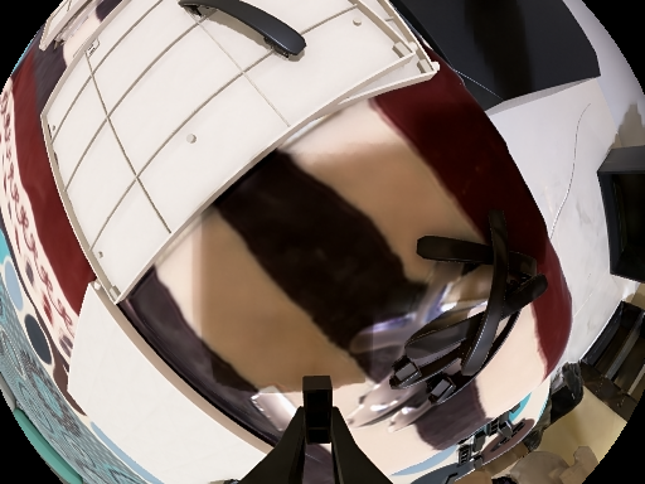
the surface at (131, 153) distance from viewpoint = 5 in.
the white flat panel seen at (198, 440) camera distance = 6 in.
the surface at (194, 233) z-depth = 6 in.
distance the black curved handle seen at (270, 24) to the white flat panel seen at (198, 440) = 12 in.
